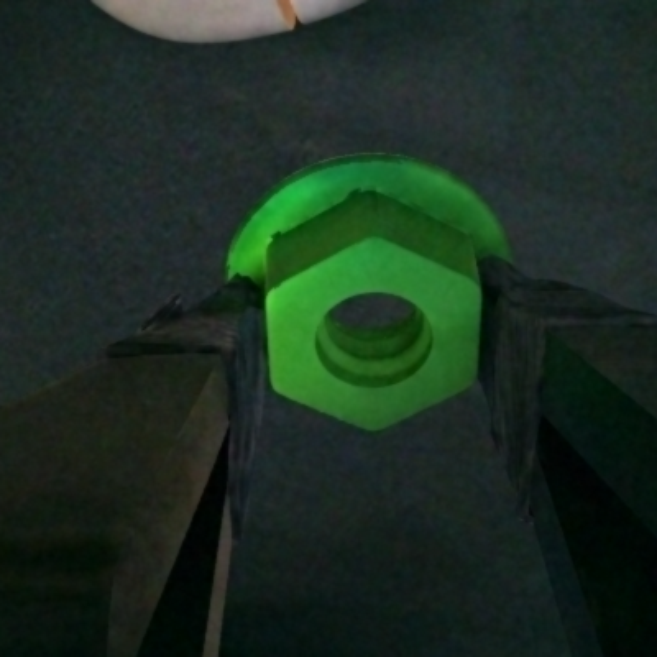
Side to side, the width of the green toy nut is about 30 mm.
The green toy nut lies at roughly 135 mm from the camera.
